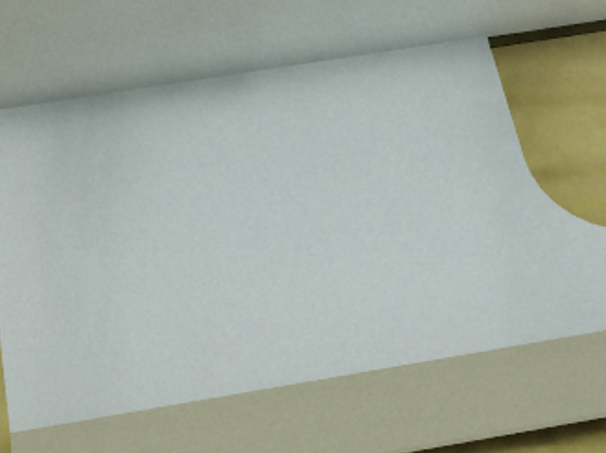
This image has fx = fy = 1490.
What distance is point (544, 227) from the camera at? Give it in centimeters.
28.4 cm
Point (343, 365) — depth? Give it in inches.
10.6 in
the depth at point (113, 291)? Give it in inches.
10.9 in
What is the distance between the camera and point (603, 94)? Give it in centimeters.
30.0 cm
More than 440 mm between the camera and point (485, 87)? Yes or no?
No
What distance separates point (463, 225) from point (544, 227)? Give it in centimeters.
1.5 cm
